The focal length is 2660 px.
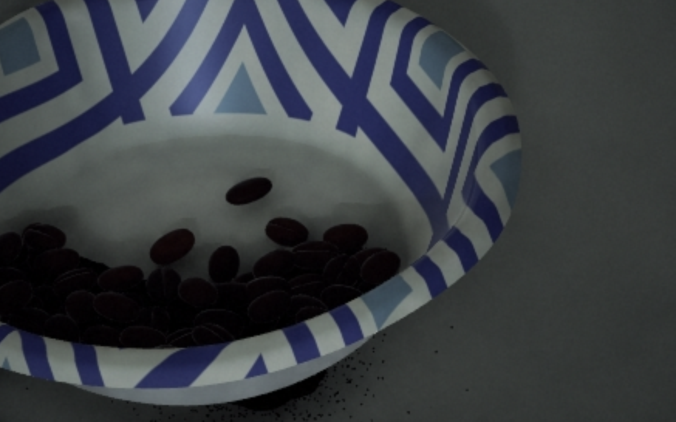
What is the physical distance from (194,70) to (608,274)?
4.52 inches

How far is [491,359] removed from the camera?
606 millimetres

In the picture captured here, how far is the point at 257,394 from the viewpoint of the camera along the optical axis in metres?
0.582

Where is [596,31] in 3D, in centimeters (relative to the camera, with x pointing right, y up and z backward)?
(6.8, 4.7, -69.7)

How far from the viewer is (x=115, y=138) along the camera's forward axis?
654 mm

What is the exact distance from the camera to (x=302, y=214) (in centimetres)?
63.6

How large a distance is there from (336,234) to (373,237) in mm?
17

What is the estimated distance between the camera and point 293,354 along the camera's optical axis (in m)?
0.546

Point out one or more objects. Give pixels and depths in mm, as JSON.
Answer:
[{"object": "bean", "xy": [53, 251], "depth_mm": 615}]

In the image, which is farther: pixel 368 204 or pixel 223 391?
pixel 368 204

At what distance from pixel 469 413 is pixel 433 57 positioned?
87 millimetres

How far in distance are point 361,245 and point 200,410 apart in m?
0.055

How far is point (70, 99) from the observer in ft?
2.129

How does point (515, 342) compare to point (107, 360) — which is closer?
point (107, 360)

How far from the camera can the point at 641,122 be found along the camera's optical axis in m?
0.668

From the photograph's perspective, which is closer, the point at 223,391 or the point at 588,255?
the point at 223,391

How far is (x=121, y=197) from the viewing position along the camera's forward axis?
0.646 metres

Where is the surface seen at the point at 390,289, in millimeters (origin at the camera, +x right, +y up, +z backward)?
(11, -17, -556)
